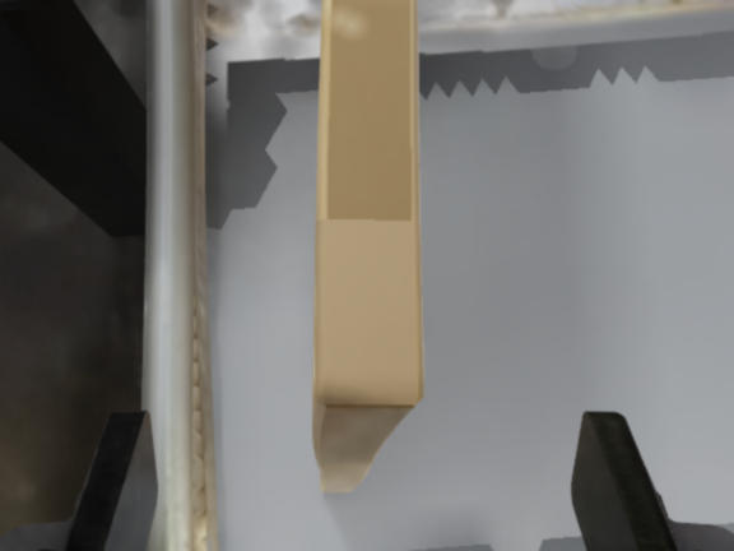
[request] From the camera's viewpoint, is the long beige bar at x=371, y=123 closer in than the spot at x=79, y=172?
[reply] Yes.
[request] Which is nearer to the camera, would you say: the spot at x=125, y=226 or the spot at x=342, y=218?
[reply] The spot at x=342, y=218.
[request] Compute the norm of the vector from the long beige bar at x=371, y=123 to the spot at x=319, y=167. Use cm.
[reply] Approximately 1.4 cm.
